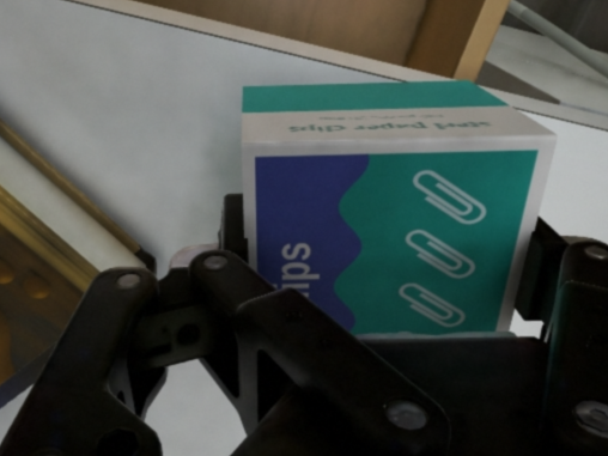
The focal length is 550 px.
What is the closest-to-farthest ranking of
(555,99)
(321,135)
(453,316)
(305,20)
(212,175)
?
(321,135) < (453,316) < (212,175) < (555,99) < (305,20)

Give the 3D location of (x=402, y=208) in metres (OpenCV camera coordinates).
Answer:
(0.023, -0.005, 0.134)

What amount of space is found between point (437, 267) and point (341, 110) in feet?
0.155

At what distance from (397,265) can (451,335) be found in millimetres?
39

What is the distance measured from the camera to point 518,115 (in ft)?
0.468

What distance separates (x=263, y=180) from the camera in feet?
0.416

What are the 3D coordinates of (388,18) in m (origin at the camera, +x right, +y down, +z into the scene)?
(0.054, -0.136, 0.365)

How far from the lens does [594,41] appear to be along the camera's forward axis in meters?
1.125

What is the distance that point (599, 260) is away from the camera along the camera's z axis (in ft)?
0.405

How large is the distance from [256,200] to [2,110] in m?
0.144

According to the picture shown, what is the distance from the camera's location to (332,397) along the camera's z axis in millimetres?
80

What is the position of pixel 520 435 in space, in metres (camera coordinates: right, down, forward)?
(0.031, 0.030, 0.082)

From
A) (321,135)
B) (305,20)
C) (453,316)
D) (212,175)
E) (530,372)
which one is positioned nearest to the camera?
(530,372)

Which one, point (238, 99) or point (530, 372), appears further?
point (238, 99)

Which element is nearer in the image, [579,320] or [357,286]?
[579,320]

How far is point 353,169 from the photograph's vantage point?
0.128 meters

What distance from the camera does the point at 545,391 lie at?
0.286 ft

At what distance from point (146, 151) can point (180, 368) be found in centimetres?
12.2

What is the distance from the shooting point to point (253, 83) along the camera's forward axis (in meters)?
0.218

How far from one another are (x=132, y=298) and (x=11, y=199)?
0.111 metres

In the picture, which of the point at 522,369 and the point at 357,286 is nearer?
the point at 522,369

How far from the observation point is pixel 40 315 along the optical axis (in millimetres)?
210
